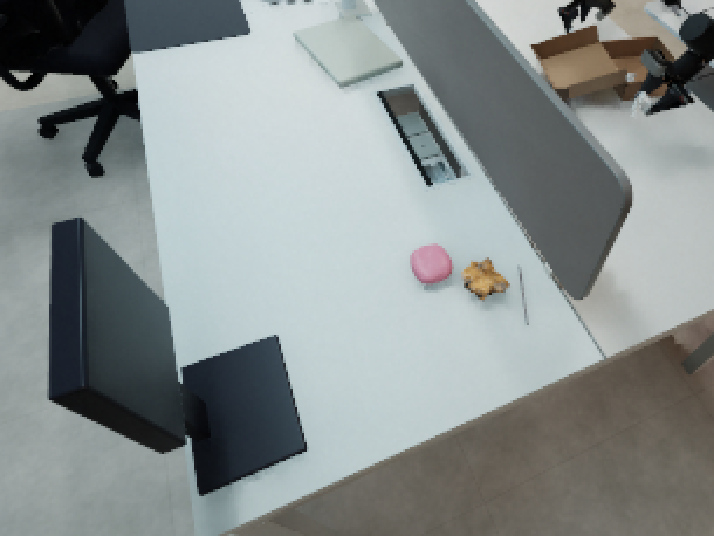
Operator: How far away from the viewer does the spot at pixel (462,29) sit? Use cm.
Robot: approx. 94 cm
Operator: Is the spot at pixel (581,352) located more distant from the camera compared to the flat rectangular slab at (331,43)? (Y/N)
Robot: N
Operator: Please report the distance between the lens and the spot at pixel (694,85). Use cm.
Robot: approx. 147 cm
Operator: depth of the desk mat at (179,15)
Use cm.
Robot: approx. 160 cm
